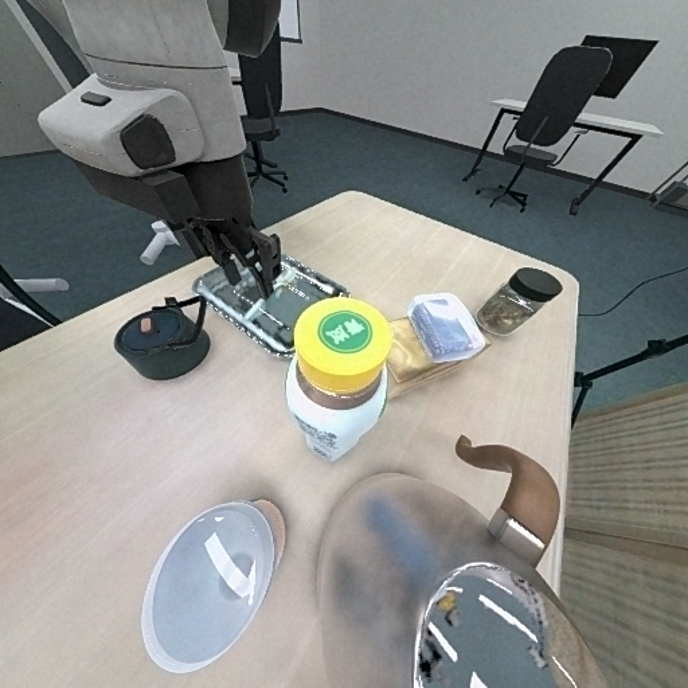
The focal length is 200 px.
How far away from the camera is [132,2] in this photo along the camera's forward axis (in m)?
0.110

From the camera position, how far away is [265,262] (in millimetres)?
245

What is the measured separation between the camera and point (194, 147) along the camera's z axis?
0.154 m

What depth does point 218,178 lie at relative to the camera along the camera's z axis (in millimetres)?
182

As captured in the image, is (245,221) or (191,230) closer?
(245,221)

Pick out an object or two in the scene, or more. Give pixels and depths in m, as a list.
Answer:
- white bottle (356,410): 0.095 m
- dark teapot (178,359): 0.264 m
- silver gooseneck kettle (389,546): 0.114 m
- glass jar (515,312): 0.315 m
- translucent plastic case (430,315): 0.248 m

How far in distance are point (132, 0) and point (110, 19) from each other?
0.016 meters

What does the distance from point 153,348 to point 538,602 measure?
1.172 ft

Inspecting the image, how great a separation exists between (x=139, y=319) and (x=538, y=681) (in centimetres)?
42.4

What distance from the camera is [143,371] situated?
25.9 centimetres

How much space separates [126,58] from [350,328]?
0.217 m

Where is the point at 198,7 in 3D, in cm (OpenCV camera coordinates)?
(-9.2, -21.1, 12.6)

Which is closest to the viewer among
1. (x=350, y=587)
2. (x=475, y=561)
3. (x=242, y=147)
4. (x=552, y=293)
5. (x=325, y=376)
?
(x=325, y=376)

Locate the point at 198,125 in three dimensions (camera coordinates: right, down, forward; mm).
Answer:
(-108, -161, 149)

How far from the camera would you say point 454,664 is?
7.3cm

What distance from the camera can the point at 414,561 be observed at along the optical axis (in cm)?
10.1

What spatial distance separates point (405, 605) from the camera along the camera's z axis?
0.089 meters

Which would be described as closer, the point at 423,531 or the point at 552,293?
the point at 423,531
